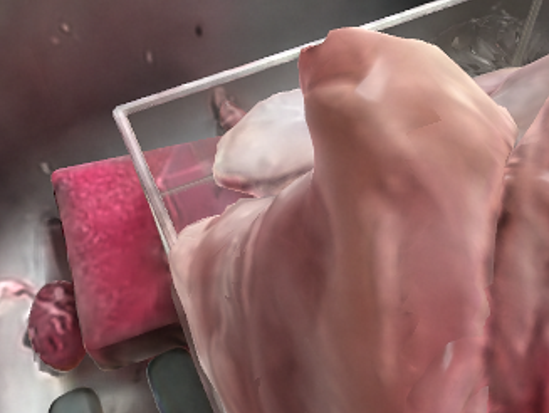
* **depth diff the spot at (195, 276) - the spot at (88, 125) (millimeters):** -114
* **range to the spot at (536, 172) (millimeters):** 112
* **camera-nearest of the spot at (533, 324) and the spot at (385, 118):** spot at (385, 118)
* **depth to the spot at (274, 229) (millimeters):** 105
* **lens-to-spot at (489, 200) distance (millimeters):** 95
